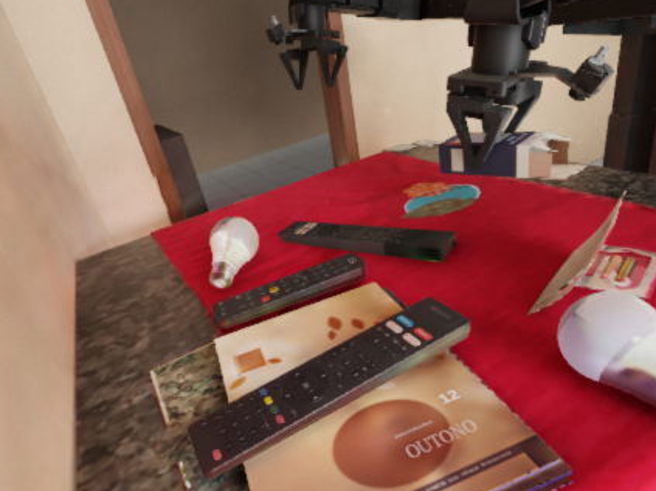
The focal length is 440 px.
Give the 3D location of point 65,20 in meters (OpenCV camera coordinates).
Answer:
(-0.715, -0.605, 1.235)

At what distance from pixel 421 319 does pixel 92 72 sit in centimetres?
133.6

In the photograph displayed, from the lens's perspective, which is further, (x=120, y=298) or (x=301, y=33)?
(x=301, y=33)

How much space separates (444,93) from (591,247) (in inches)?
66.45

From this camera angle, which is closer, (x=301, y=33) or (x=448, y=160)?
(x=448, y=160)

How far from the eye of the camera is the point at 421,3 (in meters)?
1.10

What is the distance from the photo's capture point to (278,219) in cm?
67.7

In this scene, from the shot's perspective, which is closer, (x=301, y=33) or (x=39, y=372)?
(x=39, y=372)

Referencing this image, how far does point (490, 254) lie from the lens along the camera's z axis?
0.47m

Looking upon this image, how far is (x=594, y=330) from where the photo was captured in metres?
0.27

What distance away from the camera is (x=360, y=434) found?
10.61 inches

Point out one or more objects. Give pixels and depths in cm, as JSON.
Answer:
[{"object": "magazine", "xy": [419, 417], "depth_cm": 27.4}, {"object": "white light bulb", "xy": [614, 349], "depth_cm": 25.9}, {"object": "short black remote", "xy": [248, 302], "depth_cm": 43.7}, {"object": "long black remote", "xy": [352, 372], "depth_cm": 29.9}]

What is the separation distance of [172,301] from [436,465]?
366mm

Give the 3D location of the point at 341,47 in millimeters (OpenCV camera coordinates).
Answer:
(25, -382, 905)

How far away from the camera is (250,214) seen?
0.72m

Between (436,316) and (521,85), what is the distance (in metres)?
0.28

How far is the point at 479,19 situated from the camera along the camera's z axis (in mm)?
456

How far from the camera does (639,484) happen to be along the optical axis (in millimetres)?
221
